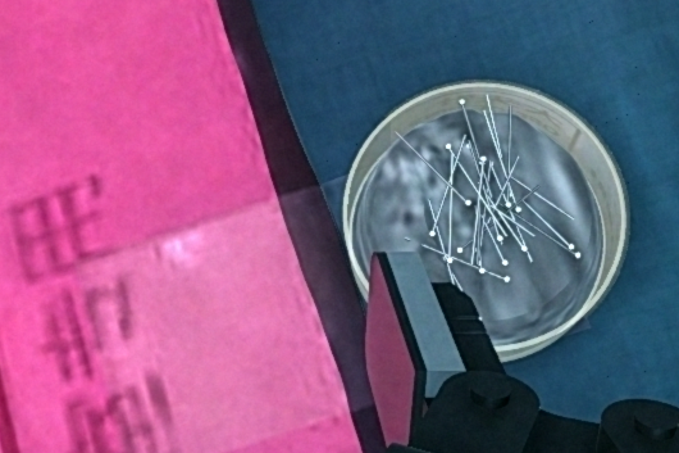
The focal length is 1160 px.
Operator: The surface at <48, 435>, left of the hand or right of it?
Robot: Confirmed: left.
Operator: How far should I advance the hand so its fingertips are level with the surface at <48, 435>?
Robot: 2.4 inches in the pointing direction.
Operator: Please tell me how far I should go up or down in the gripper's frame to center on the surface at <48, 435>.
Robot: Target offset 2.8 inches down.
